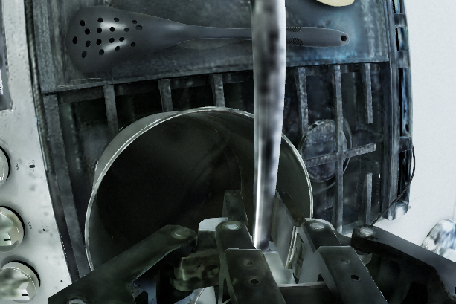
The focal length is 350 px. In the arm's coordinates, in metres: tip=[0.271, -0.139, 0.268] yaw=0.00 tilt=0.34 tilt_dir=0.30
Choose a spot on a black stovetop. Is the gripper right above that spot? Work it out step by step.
Black stovetop: at (133, 88)
Spot straight below the gripper: (155, 143)
Gap right in the picture: about -0.020 m
Gap up in the picture: about 0.057 m
Picture right, in the arm's axes = (cos(yaw), sin(yaw)) = (cos(0.00), sin(0.00)) = (1.000, 0.000)
Picture up, in the arm's axes = (-sin(yaw), cos(yaw)) = (0.000, 1.000)
Move = gap right * picture right + gap up * picture up = -0.020 * (1.000, 0.000) + 0.057 * (0.000, 1.000) = (-0.020, 0.057) m
Goal = tip + move = (0.271, -0.139) + (-0.020, 0.057) = (0.251, -0.082) m
Distance to move = sqrt((-0.020)^2 + 0.057^2) = 0.060 m
Lined up (within 0.02 m)? 0.060 >= 0.02, so no
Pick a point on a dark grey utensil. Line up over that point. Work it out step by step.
Dark grey utensil: at (172, 31)
Spot straight below the gripper: (155, 143)
Gap right in the picture: about 0.008 m
Gap up in the picture: about 0.113 m
Picture right, in the arm's axes = (cos(yaw), sin(yaw)) = (cos(0.00), sin(0.00)) = (1.000, 0.000)
Picture up, in the arm's axes = (-sin(yaw), cos(yaw)) = (0.000, 1.000)
Move = gap right * picture right + gap up * picture up = 0.008 * (1.000, 0.000) + 0.113 * (0.000, 1.000) = (0.008, 0.113) m
Goal = tip + move = (0.271, -0.139) + (0.008, 0.113) = (0.279, -0.026) m
Distance to move = sqrt(0.008^2 + 0.113^2) = 0.113 m
Lined up before moving (within 0.02 m)? 0.113 >= 0.02, so no
